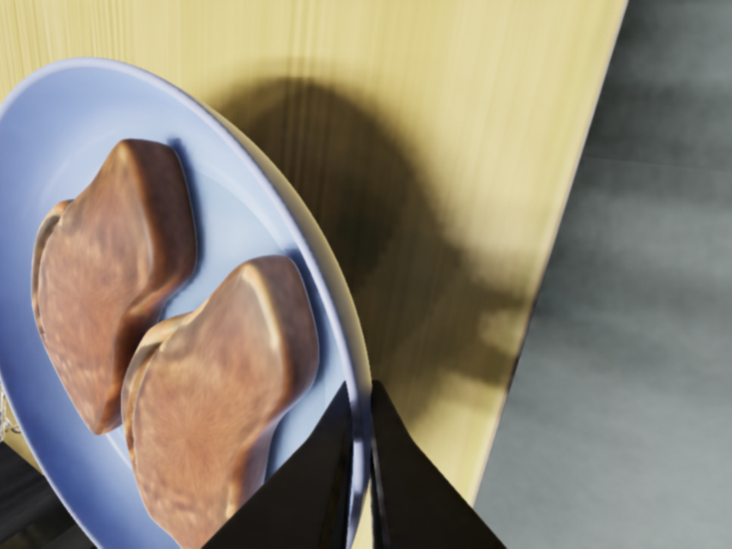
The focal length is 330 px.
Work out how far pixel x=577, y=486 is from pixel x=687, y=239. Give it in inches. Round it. Best guess: 26in.
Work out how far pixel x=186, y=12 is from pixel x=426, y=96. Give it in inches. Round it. Best guess: 5in.
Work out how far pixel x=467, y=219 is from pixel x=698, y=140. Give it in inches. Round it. Best guess: 32in.
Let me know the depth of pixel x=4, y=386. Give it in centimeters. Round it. About 18cm.
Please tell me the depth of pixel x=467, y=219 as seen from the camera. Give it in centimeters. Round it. Roughly 13cm.
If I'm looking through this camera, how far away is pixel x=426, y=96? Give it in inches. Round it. Approximately 5in.
